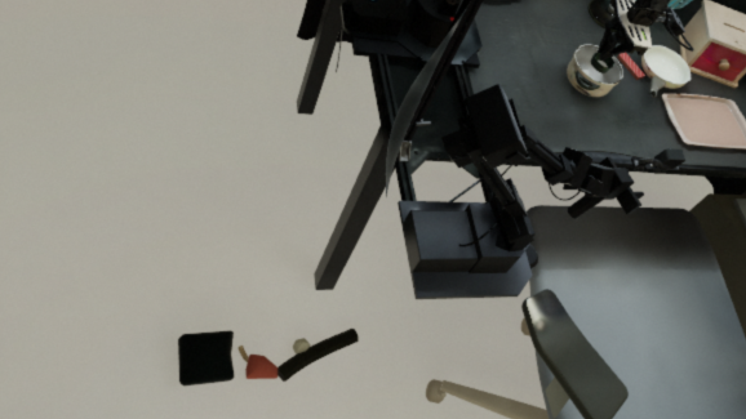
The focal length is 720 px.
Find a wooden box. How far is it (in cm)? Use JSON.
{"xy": [715, 50], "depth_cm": 170.3}
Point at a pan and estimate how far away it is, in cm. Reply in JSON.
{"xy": [657, 65], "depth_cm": 172.4}
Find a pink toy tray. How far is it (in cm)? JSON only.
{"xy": [725, 123], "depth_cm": 167.6}
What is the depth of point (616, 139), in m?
1.527
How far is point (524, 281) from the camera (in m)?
1.207
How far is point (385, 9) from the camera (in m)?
1.434
